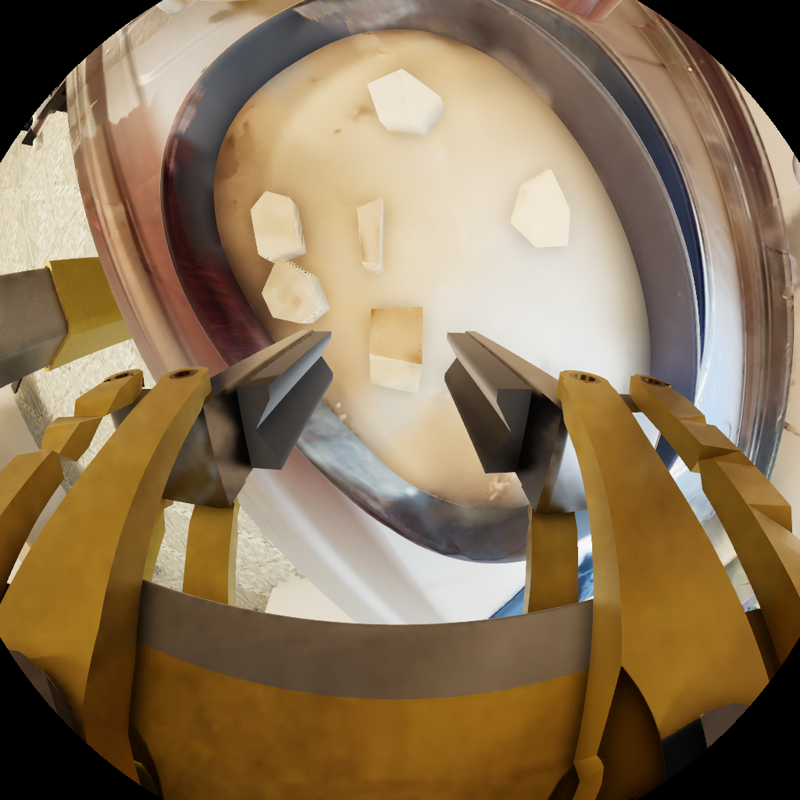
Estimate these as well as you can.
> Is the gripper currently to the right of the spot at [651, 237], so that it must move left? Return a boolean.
false
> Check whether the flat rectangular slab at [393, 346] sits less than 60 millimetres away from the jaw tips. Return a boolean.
true
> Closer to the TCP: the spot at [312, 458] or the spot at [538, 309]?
the spot at [312, 458]
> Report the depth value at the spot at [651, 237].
139 millimetres
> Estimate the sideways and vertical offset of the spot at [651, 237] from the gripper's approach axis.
right: 164 millimetres, up: 74 millimetres
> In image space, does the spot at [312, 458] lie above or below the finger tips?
below
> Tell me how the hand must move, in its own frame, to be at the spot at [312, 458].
left: 41 millimetres, down: 58 millimetres, forward: 14 millimetres
